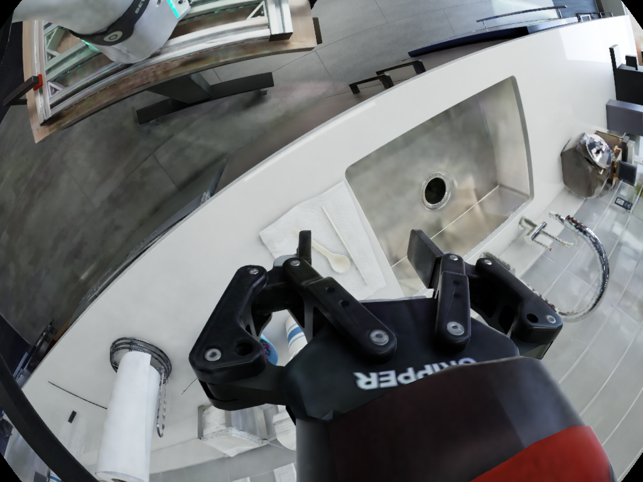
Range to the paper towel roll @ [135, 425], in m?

approximately 0.313 m

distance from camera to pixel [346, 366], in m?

approximately 0.070 m

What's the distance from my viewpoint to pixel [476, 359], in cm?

approximately 6.8 cm

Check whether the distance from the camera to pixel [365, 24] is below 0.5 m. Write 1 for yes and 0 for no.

0

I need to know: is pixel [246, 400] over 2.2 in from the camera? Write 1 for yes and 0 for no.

1

